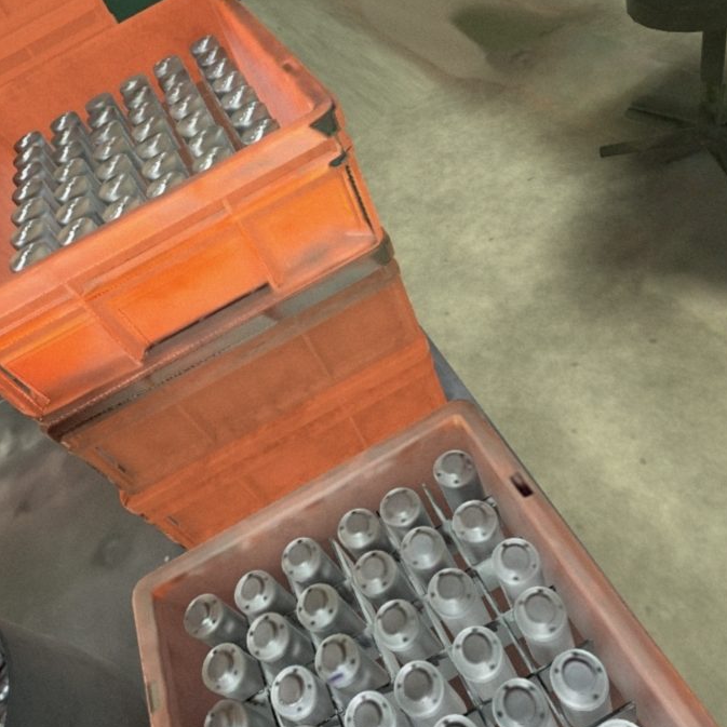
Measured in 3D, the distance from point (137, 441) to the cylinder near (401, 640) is 10.5 inches.
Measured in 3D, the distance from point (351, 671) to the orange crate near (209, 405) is 9.3 inches.
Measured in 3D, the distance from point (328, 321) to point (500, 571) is 9.2 inches.
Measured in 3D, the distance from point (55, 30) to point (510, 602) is 28.8 inches.
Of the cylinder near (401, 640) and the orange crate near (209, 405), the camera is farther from the orange crate.
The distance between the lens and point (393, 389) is 23.1 inches.
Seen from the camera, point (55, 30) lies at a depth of 27.1 inches.
